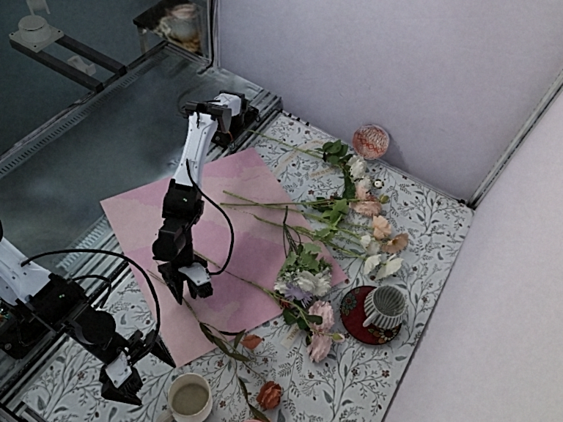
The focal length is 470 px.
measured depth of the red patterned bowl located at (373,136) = 1.55 metres.
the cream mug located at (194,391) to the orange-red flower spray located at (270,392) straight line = 0.17 metres.
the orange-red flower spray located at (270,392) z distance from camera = 1.05 metres.
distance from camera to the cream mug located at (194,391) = 1.07 metres.
